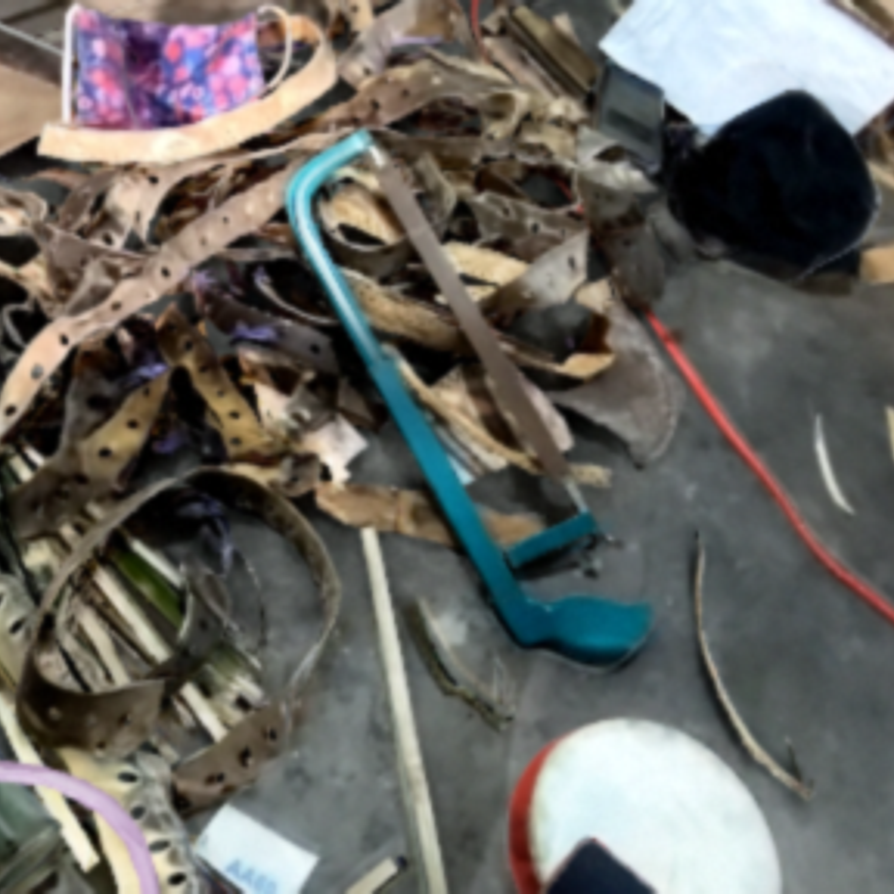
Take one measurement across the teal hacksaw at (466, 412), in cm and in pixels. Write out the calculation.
Real span ≈ 46.2 cm
Opposite edges: (325, 152), (604, 666)
Span in pixels = √((604 − 325)² + (666 − 152)²) = 585 px
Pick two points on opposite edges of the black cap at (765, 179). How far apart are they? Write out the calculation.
Real span ≈ 18.0 cm
Opposite edges: (731, 118), (816, 268)
Span in pixels = √((816 − 731)² + (268 − 118)²) = 172 px
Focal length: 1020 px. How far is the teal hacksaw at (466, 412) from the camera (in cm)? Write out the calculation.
Distance = focal length × real span / span in pixels = 1020 × 46.2 / 585 = 80.6 cm
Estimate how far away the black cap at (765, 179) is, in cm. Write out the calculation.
Distance = focal length × real span / span in pixels = 1020 × 18.0 / 172 = 106.7 cm
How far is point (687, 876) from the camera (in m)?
0.654
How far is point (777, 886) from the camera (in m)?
0.666
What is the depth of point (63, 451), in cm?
69.4
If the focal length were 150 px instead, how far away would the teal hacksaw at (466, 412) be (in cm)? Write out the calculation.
Distance = focal length × real span / span in pixels = 150 × 46.2 / 585 = 11.8 cm
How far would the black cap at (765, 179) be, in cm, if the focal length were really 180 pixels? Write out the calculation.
Distance = focal length × real span / span in pixels = 180 × 18.0 / 172 = 18.8 cm
